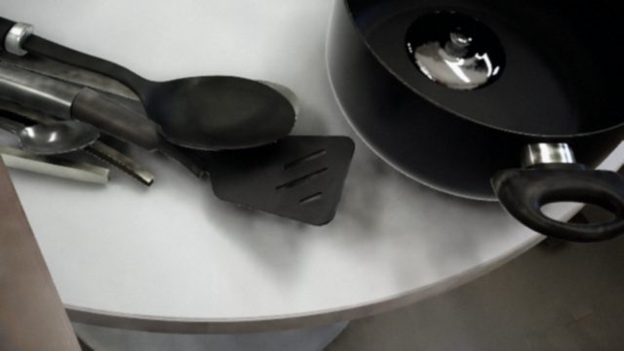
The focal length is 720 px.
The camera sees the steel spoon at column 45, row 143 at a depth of 498 mm.
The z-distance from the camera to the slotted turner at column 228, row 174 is 500 mm.
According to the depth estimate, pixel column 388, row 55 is 596 mm from the camera.
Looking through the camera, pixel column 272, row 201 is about 473 mm away.
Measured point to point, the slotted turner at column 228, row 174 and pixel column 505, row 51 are 273 mm apart.
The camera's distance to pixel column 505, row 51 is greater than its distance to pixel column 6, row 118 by 103 mm.
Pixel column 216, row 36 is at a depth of 586 mm.
